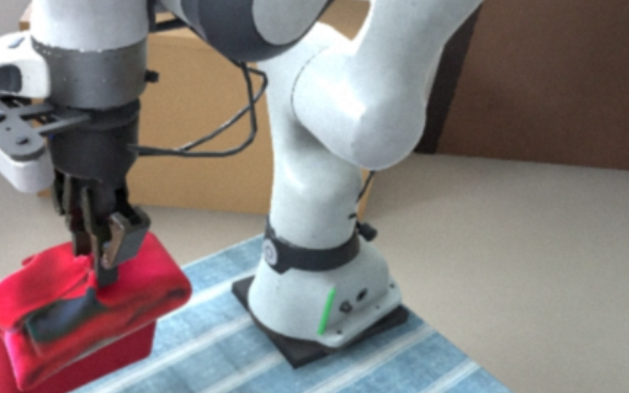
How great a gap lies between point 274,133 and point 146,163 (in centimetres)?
111.4

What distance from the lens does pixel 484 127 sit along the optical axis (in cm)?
243.4

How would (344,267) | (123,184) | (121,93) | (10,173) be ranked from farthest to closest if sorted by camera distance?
(344,267) → (123,184) → (121,93) → (10,173)

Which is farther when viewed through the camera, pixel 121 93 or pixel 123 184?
pixel 123 184

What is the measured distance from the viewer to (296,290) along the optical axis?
0.89 meters

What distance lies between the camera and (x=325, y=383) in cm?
89.7

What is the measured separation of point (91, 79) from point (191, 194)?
1.47 m

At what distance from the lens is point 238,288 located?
39.04 inches

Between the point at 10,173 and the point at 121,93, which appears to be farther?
the point at 121,93

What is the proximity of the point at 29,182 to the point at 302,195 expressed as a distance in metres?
0.40

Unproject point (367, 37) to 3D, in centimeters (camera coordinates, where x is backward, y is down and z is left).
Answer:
(-71.8, -16.7, -5.4)

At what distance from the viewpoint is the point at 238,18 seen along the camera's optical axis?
43.1 cm

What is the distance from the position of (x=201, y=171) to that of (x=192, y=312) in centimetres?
96.5

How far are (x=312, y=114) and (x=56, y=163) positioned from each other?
300 mm

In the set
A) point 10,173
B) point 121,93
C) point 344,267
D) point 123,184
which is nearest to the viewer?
point 10,173

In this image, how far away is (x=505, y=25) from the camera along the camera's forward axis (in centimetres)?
222.6

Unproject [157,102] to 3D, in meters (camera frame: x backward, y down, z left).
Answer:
(-1.753, -0.247, 0.412)

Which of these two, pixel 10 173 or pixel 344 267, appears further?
pixel 344 267

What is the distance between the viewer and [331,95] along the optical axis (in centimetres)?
71.0

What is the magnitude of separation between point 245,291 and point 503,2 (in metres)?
1.56

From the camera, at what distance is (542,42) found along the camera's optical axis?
7.446 ft

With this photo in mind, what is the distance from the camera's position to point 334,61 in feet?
2.39

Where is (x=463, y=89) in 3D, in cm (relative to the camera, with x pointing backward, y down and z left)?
(-234.0, -35.9, -49.2)
